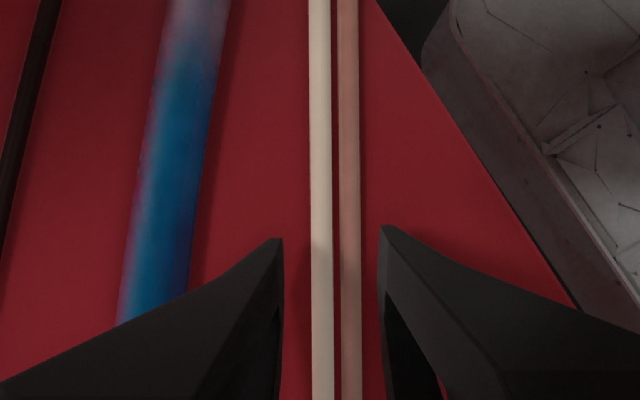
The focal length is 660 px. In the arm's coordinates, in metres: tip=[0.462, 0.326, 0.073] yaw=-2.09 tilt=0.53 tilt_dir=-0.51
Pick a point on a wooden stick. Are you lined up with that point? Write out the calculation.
Wooden stick: pixel (353, 207)
Going straight down, the gripper lands at: (329, 256)
Error right in the picture ≈ 0.005 m
Error up in the picture ≈ 0.011 m
Picture right, in the arm's axes = (cos(yaw), sin(yaw)) = (cos(-2.09), sin(-2.09)) = (-0.496, -0.868)
Picture up, in the arm's axes = (-sin(yaw), cos(yaw)) = (0.868, -0.496)
Move = error right × picture right + error up × picture up = 0.005 × (-0.496, -0.868) + 0.011 × (0.868, -0.496) = (0.007, -0.010) m
Goal = tip + move = (0.462, 0.326) + (0.007, -0.010) = (0.469, 0.316) m
Distance to move = √(0.007² + (-0.010)²) = 0.012 m
Lined up (within 0.02 m)? 0.012 < 0.02, so yes
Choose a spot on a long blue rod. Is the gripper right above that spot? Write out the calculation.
Long blue rod: pixel (192, 60)
Going straight down, the gripper lands at: (329, 256)
Error right in the picture ≈ -0.029 m
Error up in the picture ≈ 0.042 m
Picture right, in the arm's axes = (cos(yaw), sin(yaw)) = (cos(-2.09), sin(-2.09)) = (-0.496, -0.868)
Picture up, in the arm's axes = (-sin(yaw), cos(yaw)) = (0.868, -0.496)
Move = error right × picture right + error up × picture up = -0.029 × (-0.496, -0.868) + 0.042 × (0.868, -0.496) = (0.051, 0.004) m
Goal = tip + move = (0.462, 0.326) + (0.051, 0.004) = (0.513, 0.330) m
Distance to move = √(0.051² + 0.004²) = 0.051 m
Lined up (within 0.02 m)? 0.051 ≥ 0.02, so no
